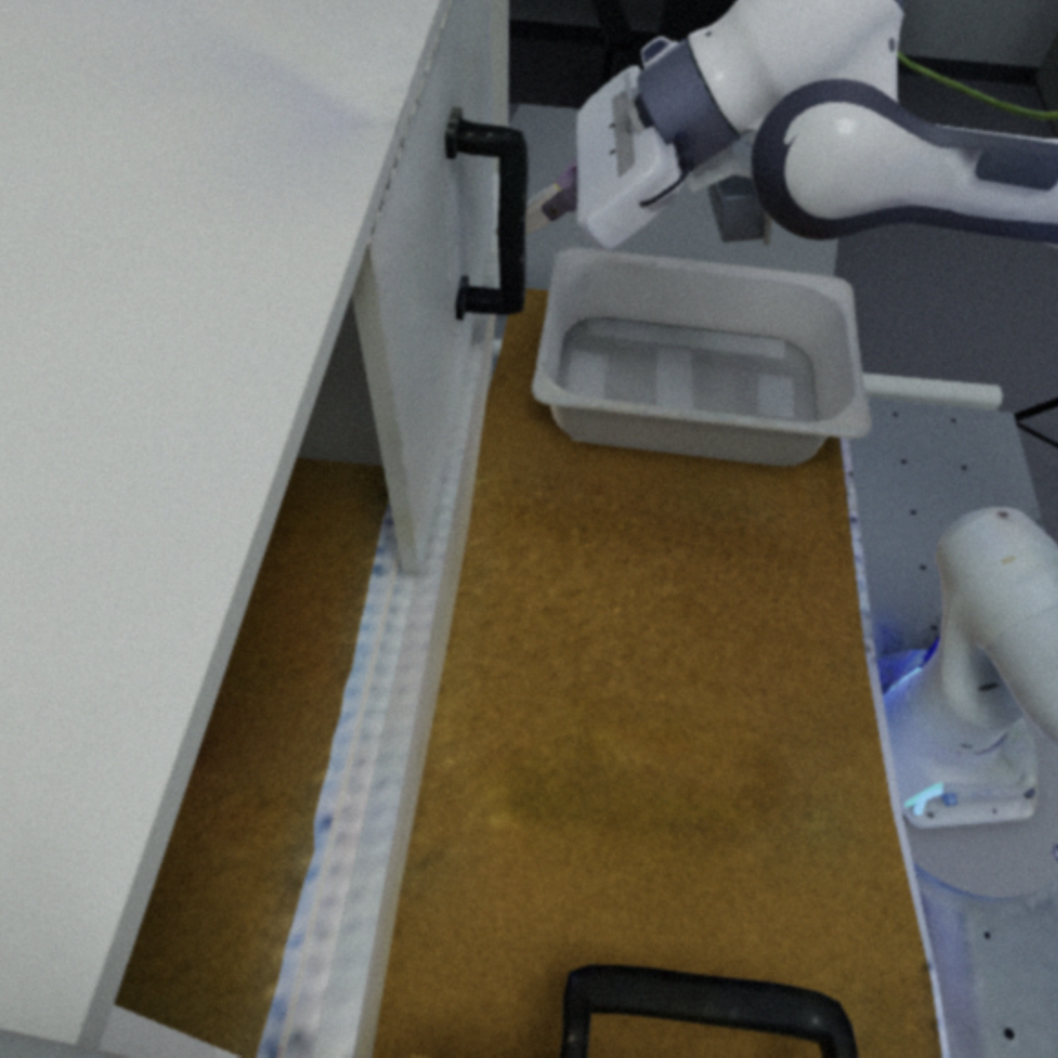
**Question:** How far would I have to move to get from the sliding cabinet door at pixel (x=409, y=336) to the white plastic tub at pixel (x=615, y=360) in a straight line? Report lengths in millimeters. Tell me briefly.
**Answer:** Close to 674 mm.

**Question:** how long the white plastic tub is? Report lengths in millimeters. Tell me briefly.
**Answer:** About 414 mm.

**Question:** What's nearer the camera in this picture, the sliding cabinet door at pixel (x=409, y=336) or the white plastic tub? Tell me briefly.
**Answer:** I'd say the sliding cabinet door.

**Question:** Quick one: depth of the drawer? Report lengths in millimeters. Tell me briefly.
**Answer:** Around 672 mm.

